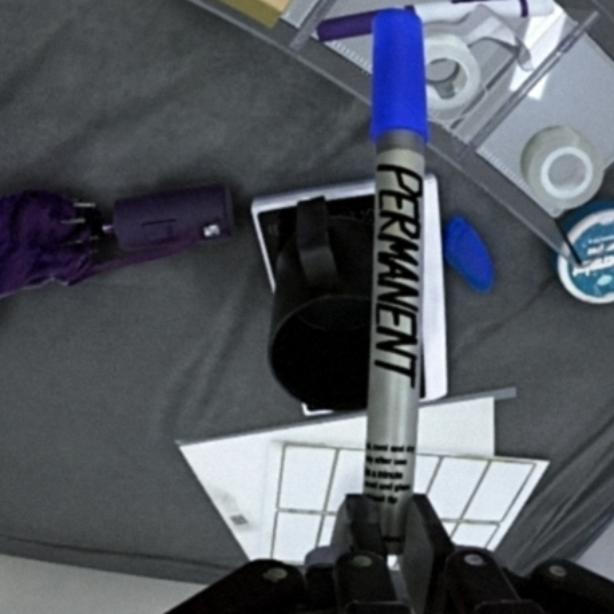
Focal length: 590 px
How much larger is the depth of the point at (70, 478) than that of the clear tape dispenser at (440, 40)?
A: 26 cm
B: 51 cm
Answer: A
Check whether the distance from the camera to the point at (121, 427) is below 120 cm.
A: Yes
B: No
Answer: A
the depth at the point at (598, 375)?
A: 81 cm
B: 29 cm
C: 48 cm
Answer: C
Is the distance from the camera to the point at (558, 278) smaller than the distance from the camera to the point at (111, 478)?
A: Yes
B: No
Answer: A
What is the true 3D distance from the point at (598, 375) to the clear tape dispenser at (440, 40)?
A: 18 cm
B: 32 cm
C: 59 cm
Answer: B
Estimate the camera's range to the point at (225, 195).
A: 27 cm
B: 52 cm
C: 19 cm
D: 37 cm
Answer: D
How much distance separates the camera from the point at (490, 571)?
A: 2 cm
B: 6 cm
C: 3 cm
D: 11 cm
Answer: D
